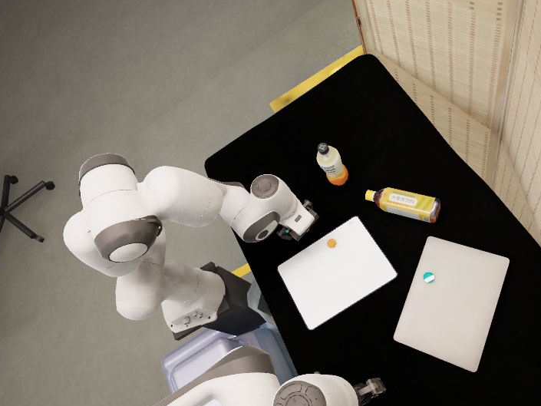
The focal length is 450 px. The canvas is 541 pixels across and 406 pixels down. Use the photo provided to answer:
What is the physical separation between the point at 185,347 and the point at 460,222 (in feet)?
3.730

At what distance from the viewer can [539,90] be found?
0.958m

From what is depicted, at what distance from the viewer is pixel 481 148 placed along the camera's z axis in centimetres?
169.6

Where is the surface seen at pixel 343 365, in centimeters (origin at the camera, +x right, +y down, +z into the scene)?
(19.7, 44.0, 121.3)

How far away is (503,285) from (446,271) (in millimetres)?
140

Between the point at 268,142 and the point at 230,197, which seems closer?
the point at 230,197

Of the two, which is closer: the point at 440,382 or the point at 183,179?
the point at 183,179

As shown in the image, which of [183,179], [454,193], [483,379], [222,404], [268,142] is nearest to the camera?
[222,404]

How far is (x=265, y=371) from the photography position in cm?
68.3

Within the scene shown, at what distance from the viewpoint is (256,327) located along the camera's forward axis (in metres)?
1.691

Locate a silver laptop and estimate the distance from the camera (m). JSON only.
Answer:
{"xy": [460, 329], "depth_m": 1.131}

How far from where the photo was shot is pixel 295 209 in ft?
3.905

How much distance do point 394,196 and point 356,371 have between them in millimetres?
490

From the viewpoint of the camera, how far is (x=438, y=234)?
1251mm

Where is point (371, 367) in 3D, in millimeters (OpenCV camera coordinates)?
(268, 435, 1186)

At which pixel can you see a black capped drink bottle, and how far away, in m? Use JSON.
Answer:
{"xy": [337, 173], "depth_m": 1.335}

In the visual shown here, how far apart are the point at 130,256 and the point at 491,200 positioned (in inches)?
37.91

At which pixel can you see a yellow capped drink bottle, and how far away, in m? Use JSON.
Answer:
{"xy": [429, 209], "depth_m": 1.223}

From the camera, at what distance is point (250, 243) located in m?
1.456

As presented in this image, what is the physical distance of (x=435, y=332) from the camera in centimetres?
115.0

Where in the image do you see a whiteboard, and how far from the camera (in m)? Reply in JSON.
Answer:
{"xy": [318, 282], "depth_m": 1.321}
